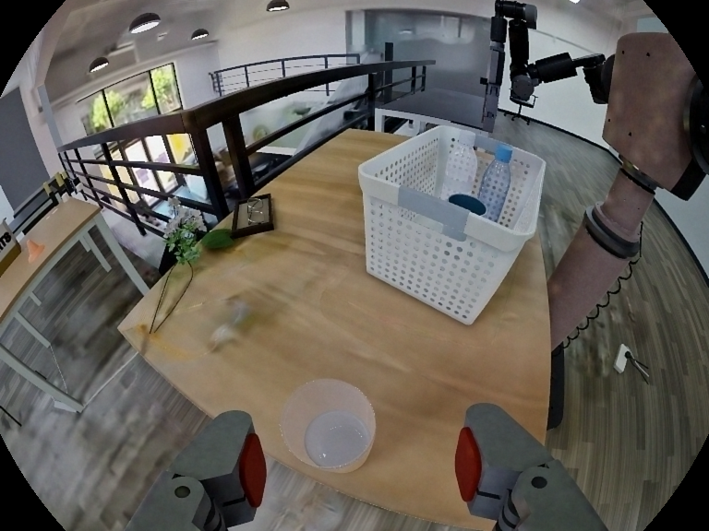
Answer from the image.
The white plastic basket at pixel (486,259) vs the dark brown shallow tray at pixel (238,230): is the first one farther from the camera? True or false?
Answer:
False
i need the depth for the spot at pixel (353,475)
I need it in centimetres. Leave out the unit.
Answer:
26.7
Estimate the extra distance from the camera to the clear plastic cup at pixel (312,415) compared with the spot at pixel (216,463). I need it in centimetres. Leave out the unit.
Answer:
16.7
